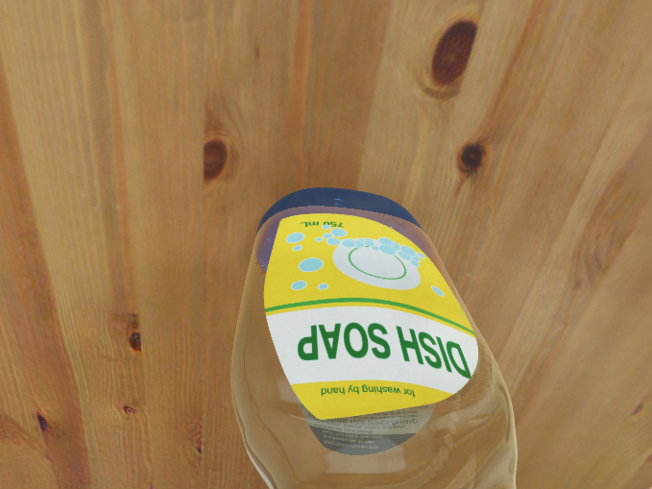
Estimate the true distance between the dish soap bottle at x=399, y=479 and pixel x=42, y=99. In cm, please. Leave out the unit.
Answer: 26.2
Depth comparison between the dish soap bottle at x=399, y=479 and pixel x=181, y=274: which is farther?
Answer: pixel x=181, y=274
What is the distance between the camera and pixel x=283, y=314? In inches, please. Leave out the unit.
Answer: 6.5
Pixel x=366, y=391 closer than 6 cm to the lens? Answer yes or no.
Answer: No
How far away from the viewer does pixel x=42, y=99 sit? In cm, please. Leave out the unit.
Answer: 25.0
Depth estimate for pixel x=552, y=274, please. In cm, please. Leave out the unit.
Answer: 33.3
